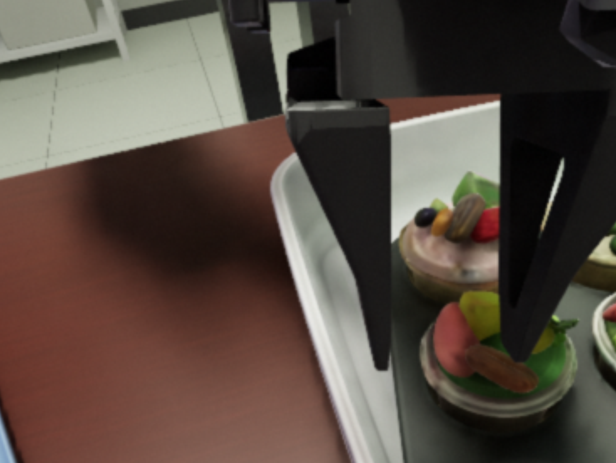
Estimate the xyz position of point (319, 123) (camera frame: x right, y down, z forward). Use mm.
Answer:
(3, -20, 121)

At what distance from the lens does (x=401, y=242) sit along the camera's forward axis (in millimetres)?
356

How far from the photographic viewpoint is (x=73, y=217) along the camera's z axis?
0.518 m

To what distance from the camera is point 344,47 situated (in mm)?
120

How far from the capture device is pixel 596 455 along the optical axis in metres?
0.250

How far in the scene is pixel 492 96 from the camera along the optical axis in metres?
0.592

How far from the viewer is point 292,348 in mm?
367

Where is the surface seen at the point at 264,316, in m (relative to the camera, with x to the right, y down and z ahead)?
(-0.027, 0.056, 0.393)

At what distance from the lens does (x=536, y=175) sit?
0.174 m

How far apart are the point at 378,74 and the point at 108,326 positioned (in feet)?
1.096

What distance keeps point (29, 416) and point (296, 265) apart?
0.185 meters

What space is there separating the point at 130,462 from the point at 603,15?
12.47 inches

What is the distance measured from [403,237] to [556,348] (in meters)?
0.114

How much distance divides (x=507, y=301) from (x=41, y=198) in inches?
18.72

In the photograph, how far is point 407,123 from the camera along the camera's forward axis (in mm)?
415

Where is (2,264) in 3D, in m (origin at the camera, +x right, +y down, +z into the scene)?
(-0.231, 0.027, 0.478)

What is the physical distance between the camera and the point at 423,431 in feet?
0.890

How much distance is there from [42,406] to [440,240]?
250mm
